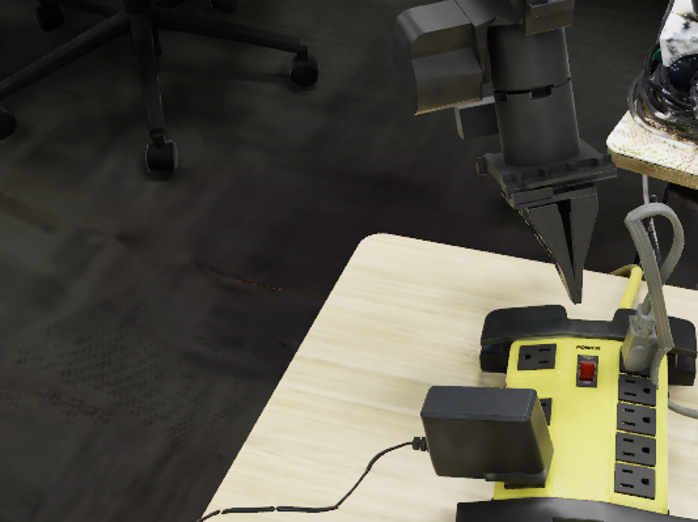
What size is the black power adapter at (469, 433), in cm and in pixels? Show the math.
Physical span ≈ 8.5 cm
Edge pixels: (424, 430), (551, 439)
Span in the image = √((551 − 424)² + (439 − 430)²) = 127 px
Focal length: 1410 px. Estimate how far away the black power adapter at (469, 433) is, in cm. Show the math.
Distance = focal length × physical span ÷ span in the image = 1410 × 8.5 ÷ 127 = 94.4 cm
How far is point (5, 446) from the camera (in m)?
2.189
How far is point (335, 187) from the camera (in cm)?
265.3
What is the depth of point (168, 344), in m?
2.349
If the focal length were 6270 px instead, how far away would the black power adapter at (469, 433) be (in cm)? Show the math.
Distance = focal length × physical span ÷ span in the image = 6270 × 8.5 ÷ 127 = 419.6 cm
